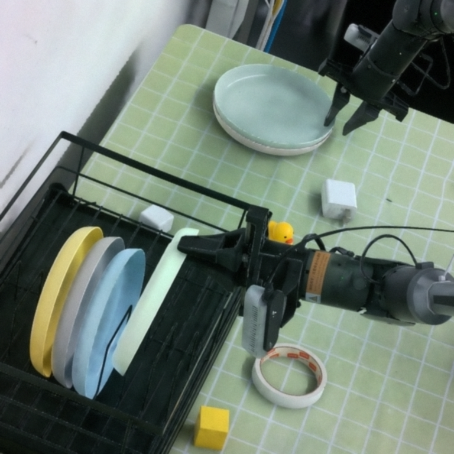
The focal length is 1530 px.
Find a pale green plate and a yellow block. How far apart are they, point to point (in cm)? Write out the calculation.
Pale green plate: at (246, 105), depth ~ 227.1 cm
Yellow block: at (211, 418), depth ~ 179.0 cm
Offset across the image ~ 40.6 cm
Depth offset = 227.1 - 179.0 = 48.1 cm
Distance = sqrt(offset across the image**2 + depth offset**2) = sqrt(40.6**2 + 48.1**2) = 62.9 cm
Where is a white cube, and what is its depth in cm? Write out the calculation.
Position in the image: (341, 202)
Edge pixels: (337, 180), (340, 219)
Apparent size = sqrt((340 - 337)**2 + (219 - 180)**2) = 39 px
Actual size ~ 5.8 cm
Depth = focal length * actual size / apparent size = 1530 * 5.8 / 39 = 227.5 cm
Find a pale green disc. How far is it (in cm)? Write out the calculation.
Position in the image: (132, 342)
Edge pixels: (115, 368), (188, 227)
Apparent size = sqrt((188 - 115)**2 + (368 - 227)**2) = 159 px
Actual size ~ 17.5 cm
Depth = focal length * actual size / apparent size = 1530 * 17.5 / 159 = 168.4 cm
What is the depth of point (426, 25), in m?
2.07
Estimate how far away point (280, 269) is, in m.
1.61
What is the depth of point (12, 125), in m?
1.87
